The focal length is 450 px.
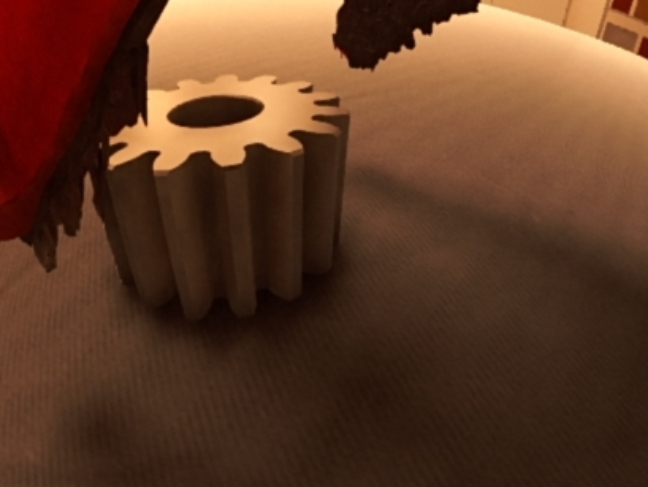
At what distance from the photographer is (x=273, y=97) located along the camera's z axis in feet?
0.24

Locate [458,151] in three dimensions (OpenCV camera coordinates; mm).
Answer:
(38, -27, 122)

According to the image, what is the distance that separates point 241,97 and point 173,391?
0.05 m

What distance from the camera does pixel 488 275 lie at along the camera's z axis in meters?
0.08

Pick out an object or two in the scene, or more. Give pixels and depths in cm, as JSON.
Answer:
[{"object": "metal gear", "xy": [198, 197], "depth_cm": 6.0}]

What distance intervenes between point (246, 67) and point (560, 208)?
14.2 centimetres

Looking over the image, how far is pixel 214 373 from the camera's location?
5.9 centimetres

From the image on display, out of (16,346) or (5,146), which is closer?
(5,146)

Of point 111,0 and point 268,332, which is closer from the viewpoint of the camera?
point 111,0

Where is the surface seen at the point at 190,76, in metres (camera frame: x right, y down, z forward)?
(-0.056, -0.070, 0.174)

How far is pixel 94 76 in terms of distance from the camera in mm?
23

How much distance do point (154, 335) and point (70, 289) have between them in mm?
22

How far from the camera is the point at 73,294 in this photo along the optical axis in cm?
7.1

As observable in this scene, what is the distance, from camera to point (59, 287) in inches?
2.86

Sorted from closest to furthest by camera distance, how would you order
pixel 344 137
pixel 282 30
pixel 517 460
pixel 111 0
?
pixel 111 0, pixel 517 460, pixel 344 137, pixel 282 30

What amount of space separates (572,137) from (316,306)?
0.13 m

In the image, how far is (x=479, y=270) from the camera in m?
0.08

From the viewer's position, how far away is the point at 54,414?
2.05 inches
